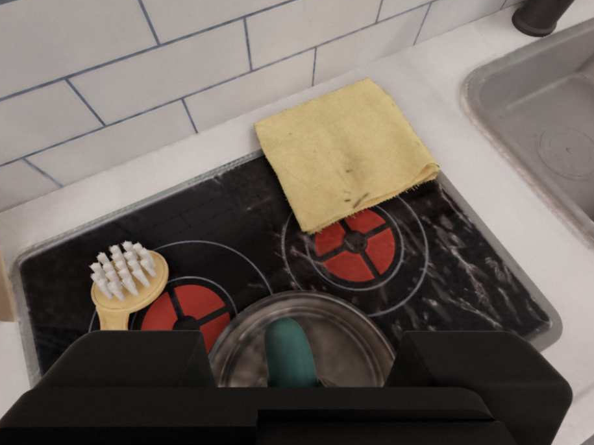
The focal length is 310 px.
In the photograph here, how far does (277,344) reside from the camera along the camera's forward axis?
5.65 inches

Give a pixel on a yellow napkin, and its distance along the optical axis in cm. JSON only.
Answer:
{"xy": [321, 137], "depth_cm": 21.8}

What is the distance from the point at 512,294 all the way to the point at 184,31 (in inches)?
9.43

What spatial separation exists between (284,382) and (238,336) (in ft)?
0.135

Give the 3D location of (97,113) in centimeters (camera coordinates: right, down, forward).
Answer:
(-11.7, -6.4, 18.0)

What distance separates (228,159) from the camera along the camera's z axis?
22.5 cm

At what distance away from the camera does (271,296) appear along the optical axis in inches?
6.15

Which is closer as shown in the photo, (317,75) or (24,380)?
(24,380)

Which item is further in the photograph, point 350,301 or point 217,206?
point 217,206

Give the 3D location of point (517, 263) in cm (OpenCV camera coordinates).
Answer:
(13.6, 2.6, 19.6)

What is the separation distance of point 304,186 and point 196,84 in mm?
95

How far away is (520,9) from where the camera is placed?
0.277m

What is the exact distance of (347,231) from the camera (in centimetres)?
20.2

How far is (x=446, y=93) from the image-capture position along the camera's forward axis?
0.825ft

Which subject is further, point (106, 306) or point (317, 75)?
point (317, 75)

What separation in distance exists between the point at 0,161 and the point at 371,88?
0.245 meters

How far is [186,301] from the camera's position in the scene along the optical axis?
18.3cm

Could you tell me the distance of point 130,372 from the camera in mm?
42

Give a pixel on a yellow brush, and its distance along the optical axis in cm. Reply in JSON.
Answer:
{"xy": [128, 286], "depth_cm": 15.7}
